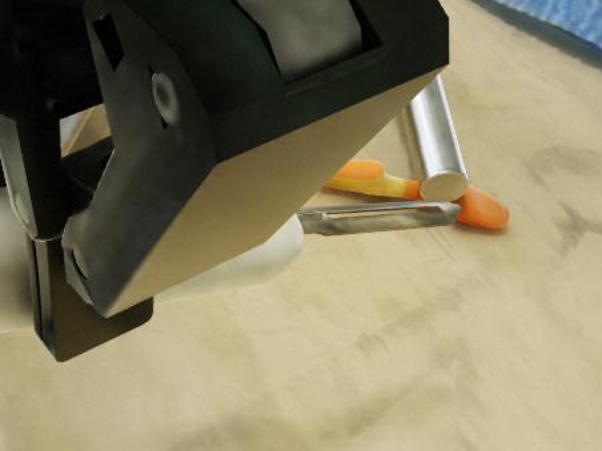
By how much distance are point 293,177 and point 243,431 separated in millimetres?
181

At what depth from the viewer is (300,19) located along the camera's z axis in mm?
90

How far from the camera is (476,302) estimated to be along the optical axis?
38.0 cm

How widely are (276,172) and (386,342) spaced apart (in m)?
0.242

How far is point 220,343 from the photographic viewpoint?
30.2 centimetres

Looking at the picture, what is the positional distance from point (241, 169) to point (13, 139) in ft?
0.169

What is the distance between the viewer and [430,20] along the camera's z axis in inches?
3.78

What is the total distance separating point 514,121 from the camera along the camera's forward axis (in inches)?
20.13

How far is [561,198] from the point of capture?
472 mm

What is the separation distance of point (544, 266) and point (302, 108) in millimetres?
345

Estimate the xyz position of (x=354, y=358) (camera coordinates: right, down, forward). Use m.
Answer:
(0.017, 0.043, 0.326)

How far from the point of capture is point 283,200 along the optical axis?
0.393ft

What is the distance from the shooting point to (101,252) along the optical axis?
0.121m

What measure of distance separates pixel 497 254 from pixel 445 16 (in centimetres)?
32.3

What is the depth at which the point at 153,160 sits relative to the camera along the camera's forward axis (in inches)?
3.80

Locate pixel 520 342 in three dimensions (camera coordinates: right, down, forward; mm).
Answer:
(76, 42, 374)

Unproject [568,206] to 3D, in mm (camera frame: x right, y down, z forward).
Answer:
(114, -7, 469)
